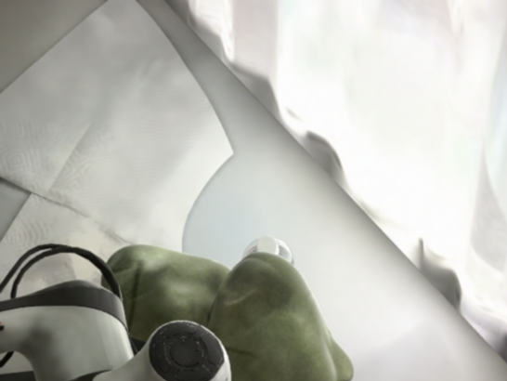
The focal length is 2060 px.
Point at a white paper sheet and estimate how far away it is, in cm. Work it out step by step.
Location: (91, 109)
Opposite edges: (28, 67), (218, 168)
Size in pixels = √((218 - 28)² + (168 - 67)²) = 215 px
True size ≈ 29.3 cm
Distance = focal length · true size / size in pixels = 2060 · 29.3 / 215 = 280.7 cm
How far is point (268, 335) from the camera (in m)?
2.225
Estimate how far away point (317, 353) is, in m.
2.236
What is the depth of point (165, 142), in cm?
269.6
